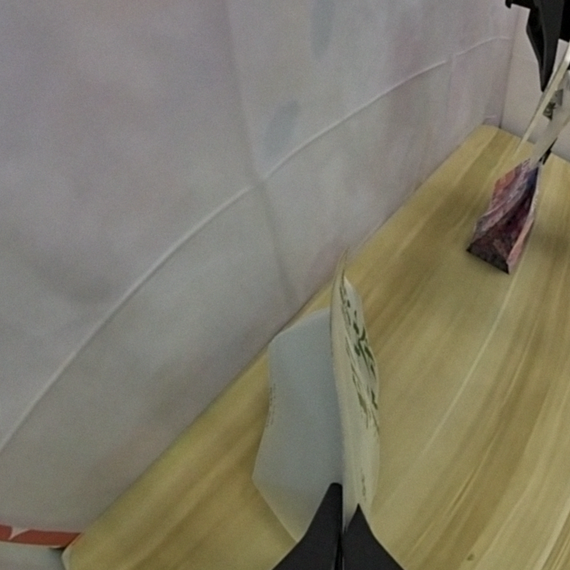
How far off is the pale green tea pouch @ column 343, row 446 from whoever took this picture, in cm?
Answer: 8.2 centimeters.
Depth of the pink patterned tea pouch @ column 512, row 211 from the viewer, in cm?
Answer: 29.6 centimeters.
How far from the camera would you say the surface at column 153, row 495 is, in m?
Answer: 0.256 meters.
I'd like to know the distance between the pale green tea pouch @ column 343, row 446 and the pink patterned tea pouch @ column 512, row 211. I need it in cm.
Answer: 34.0 centimeters.
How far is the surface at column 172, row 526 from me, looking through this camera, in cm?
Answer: 23.8 centimeters.
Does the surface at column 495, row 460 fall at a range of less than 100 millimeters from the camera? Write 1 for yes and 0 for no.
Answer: 0
